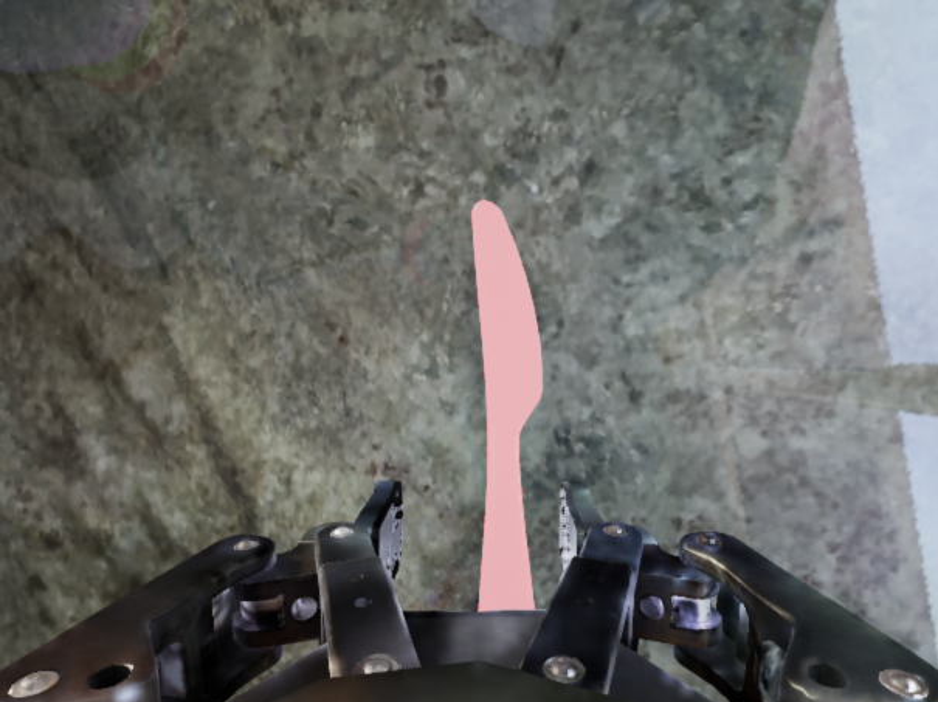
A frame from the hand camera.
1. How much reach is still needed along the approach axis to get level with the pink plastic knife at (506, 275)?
47 millimetres
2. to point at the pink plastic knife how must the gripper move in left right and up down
right by 8 millimetres / up by 68 millimetres
